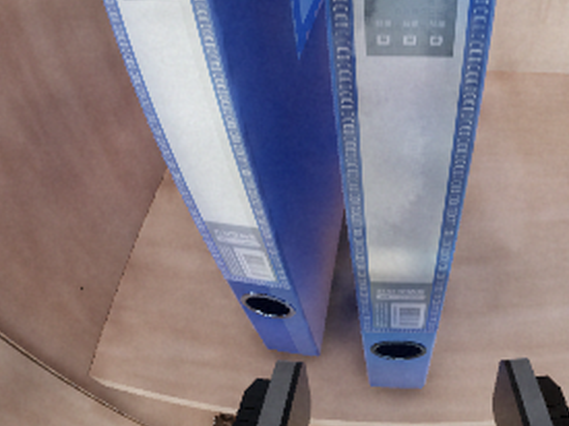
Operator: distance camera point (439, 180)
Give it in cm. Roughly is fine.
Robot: 12 centimetres
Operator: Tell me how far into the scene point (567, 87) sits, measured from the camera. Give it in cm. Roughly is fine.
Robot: 44 centimetres
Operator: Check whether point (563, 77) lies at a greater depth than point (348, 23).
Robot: Yep
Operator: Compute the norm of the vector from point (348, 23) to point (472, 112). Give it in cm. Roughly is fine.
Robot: 4 centimetres
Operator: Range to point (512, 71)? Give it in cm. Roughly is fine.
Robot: 47 centimetres
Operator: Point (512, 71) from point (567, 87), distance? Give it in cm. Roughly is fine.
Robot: 7 centimetres
